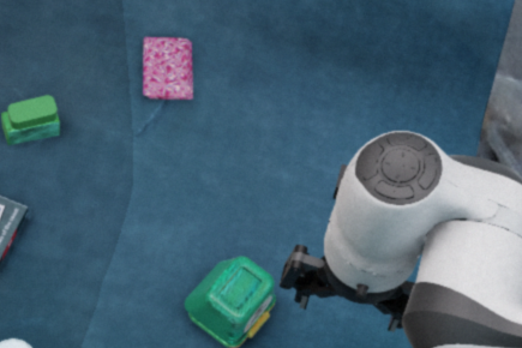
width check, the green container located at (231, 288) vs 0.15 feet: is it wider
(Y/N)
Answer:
Y.
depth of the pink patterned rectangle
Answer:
Roughly 6.8 feet.
